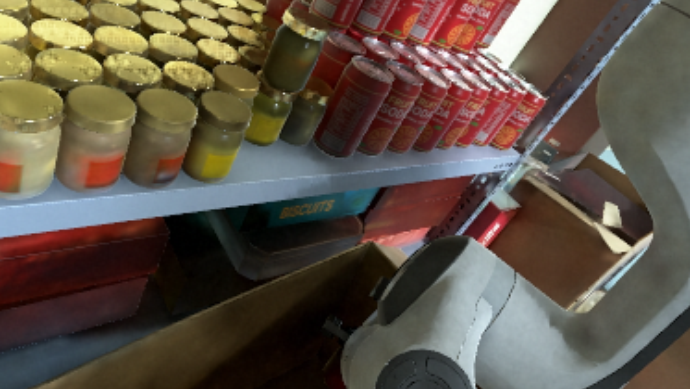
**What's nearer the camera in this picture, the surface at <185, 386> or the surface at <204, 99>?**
surface at <204, 99>

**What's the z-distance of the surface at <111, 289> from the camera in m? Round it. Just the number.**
0.54

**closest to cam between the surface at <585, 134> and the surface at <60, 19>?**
surface at <60, 19>

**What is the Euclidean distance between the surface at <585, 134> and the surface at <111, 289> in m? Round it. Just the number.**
1.15

